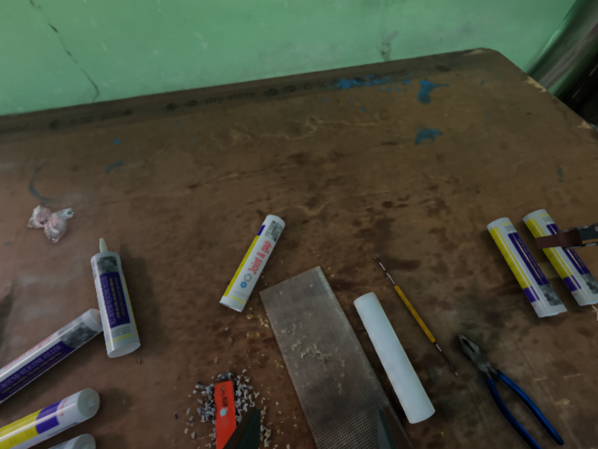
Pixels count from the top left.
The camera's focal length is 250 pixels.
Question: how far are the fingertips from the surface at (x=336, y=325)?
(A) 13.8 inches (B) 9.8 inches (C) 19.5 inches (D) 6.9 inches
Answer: (A)

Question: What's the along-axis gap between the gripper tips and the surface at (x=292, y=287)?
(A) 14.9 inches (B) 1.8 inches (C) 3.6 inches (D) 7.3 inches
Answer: (A)

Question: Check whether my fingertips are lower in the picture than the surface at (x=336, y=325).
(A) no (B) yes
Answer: (B)

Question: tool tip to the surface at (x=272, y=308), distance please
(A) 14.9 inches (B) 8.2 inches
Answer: (A)

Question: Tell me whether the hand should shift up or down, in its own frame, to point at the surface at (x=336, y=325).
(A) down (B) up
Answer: (A)

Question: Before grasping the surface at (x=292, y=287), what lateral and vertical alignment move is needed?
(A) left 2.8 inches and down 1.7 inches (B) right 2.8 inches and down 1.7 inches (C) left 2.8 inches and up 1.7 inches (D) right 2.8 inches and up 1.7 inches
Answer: (C)

